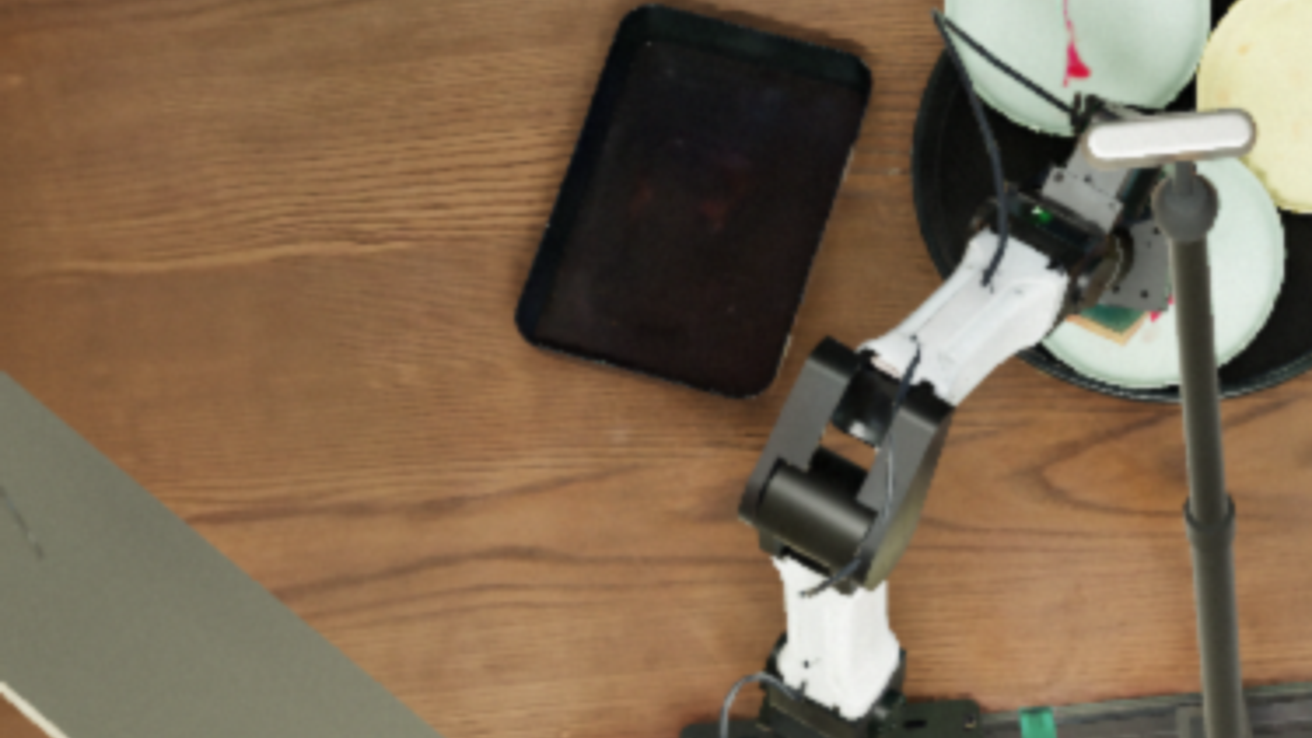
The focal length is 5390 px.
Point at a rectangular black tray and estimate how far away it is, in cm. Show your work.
Pixel: (701, 166)
Edges: (634, 381), (754, 28)
Span in pixels = √((754 − 634)² + (381 − 28)²) = 373 px
Real span ≈ 26.4 cm
Distance = focal length × real span / span in pixels = 5390 × 26.4 / 373 = 381.5 cm
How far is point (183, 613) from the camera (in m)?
1.79
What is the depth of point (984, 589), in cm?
360.6
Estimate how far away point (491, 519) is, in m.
3.65
